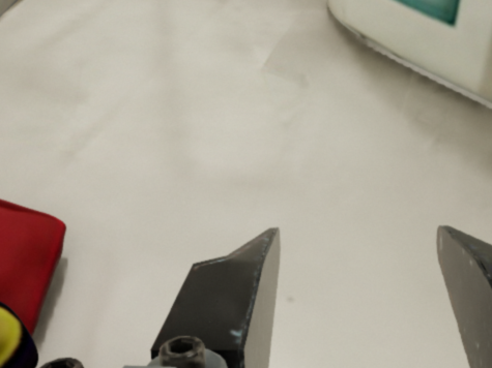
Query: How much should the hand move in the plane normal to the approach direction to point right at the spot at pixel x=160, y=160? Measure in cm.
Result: It's 11.7 centimetres left and 5.3 centimetres down in the gripper's frame.
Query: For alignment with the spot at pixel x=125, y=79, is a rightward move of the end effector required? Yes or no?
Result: no
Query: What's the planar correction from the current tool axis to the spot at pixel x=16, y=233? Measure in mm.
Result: Move 156 millimetres left and 58 millimetres down.
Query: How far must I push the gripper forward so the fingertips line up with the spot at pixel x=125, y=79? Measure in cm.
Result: 35.6 centimetres forward.
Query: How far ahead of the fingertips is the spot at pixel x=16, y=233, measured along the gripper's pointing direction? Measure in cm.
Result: Roughly 14.1 centimetres ahead of the tips.
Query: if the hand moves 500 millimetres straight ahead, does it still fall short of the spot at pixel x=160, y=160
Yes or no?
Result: no
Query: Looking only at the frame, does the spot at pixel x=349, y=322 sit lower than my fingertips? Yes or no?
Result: Yes.
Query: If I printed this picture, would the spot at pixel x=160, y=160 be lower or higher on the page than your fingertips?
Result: In the picture, the spot at pixel x=160, y=160 appears higher than the fingertips.
